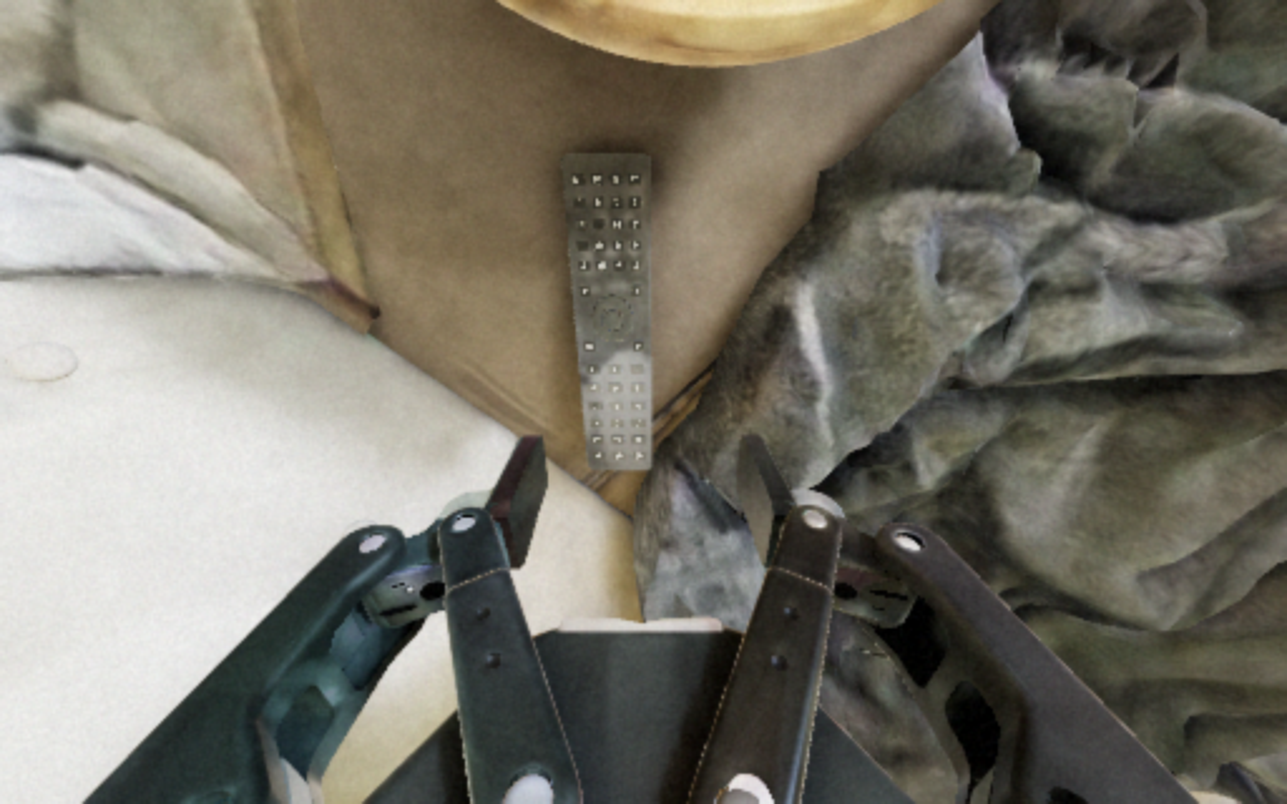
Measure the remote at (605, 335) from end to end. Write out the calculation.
Physical size ≈ 18.2 cm
Opposite edges: (605, 153), (605, 469)
Size in the image = 469 − 153 = 316 px
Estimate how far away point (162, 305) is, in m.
0.208
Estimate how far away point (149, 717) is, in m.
0.151
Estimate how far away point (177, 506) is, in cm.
18.0
